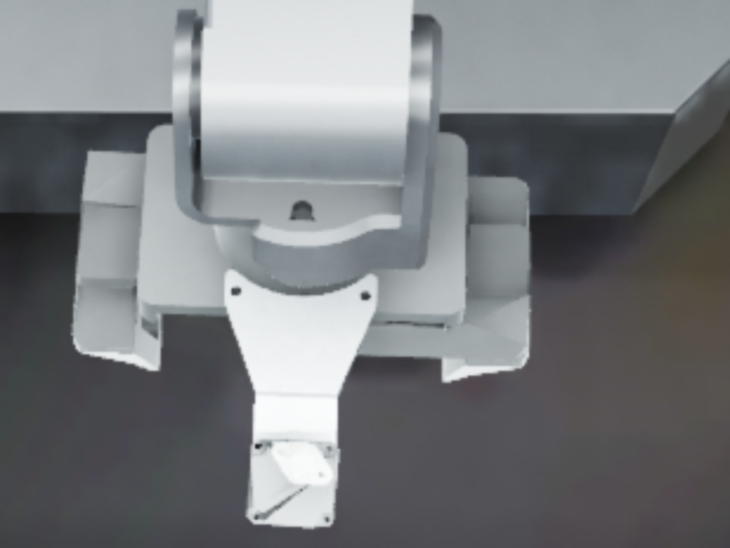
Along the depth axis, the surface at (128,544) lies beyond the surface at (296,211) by 96 cm.
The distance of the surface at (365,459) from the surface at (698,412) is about 23 cm.
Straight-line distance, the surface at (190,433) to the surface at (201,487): 4 cm.
